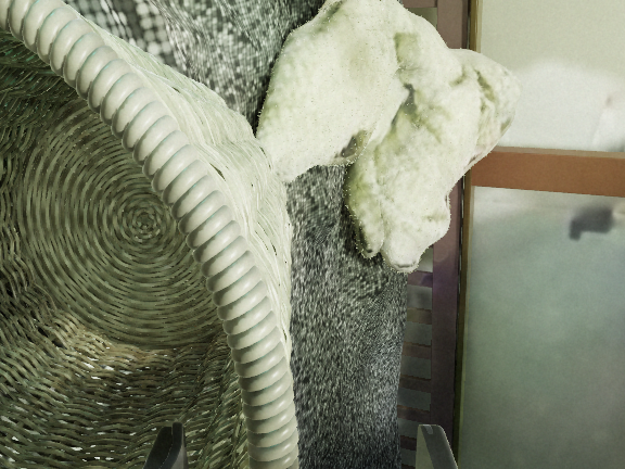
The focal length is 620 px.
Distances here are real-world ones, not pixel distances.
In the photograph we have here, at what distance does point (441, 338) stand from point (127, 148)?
1.380 metres

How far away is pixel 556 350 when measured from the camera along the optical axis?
151.6 centimetres

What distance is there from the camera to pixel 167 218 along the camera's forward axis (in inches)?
16.29

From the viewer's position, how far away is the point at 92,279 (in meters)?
0.433

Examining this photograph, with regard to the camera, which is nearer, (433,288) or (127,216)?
(127,216)

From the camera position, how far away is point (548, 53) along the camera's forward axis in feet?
4.093

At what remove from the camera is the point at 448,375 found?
1.483 metres

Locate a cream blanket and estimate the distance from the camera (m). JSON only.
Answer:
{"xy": [383, 125], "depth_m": 0.966}

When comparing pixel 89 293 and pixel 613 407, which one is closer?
pixel 89 293

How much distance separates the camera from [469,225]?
1.290 metres

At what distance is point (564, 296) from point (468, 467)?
625 millimetres

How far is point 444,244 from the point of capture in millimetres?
1344

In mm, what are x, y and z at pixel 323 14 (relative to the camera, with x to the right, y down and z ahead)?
(14, -262, 745)

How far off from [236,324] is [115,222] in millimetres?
303

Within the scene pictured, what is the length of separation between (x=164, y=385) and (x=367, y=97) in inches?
20.00

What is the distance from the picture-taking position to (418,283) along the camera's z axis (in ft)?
4.654

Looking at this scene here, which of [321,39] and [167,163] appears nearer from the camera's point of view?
[167,163]

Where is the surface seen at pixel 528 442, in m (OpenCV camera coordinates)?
(0.574, 0.551, 1.660)

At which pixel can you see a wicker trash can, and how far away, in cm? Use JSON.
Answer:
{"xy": [124, 253], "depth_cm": 42.3}
